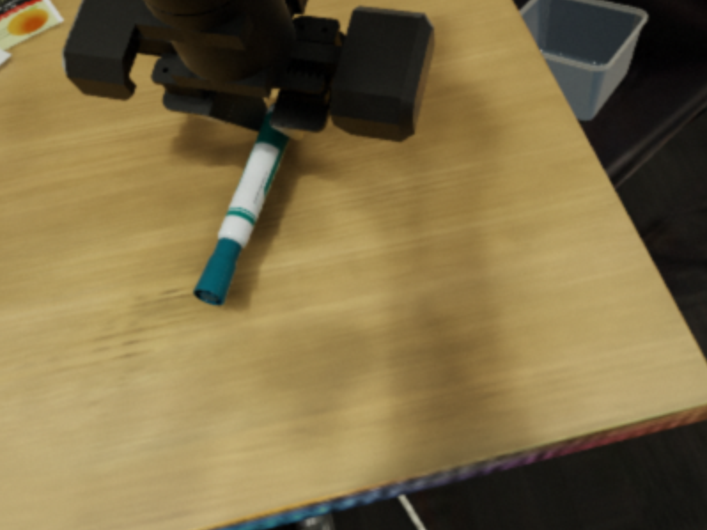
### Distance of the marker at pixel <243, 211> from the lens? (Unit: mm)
About 397 millimetres.

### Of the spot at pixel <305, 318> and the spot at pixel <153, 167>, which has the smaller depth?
The spot at pixel <305, 318>.

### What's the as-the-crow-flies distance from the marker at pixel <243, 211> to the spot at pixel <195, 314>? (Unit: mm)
About 63 millimetres.

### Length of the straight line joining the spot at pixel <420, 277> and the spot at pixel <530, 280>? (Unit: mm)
About 60 millimetres.

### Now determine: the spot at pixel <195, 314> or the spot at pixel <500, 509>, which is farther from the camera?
The spot at pixel <500, 509>.

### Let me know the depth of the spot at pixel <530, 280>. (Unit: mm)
About 394 millimetres.

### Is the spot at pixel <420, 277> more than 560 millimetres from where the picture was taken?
No.

